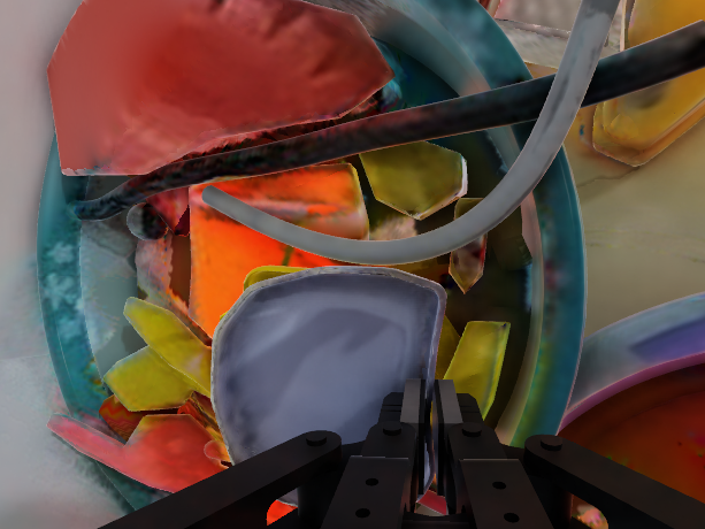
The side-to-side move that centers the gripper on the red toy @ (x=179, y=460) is 16.5 centimetres left.
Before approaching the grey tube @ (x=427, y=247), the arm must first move 0.1 centimetres left and 5.2 centimetres up.
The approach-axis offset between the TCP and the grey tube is 4.9 centimetres.
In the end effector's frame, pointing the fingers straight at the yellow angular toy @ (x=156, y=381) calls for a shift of 17.9 centimetres left and 4.2 centimetres down.
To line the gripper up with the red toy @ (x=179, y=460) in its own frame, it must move 9.6 centimetres down.
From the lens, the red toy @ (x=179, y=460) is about 30.1 centimetres away.
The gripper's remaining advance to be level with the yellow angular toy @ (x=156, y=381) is 12.9 centimetres.
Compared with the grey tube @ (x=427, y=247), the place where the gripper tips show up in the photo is lower.
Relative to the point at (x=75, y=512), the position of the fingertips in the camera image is higher.
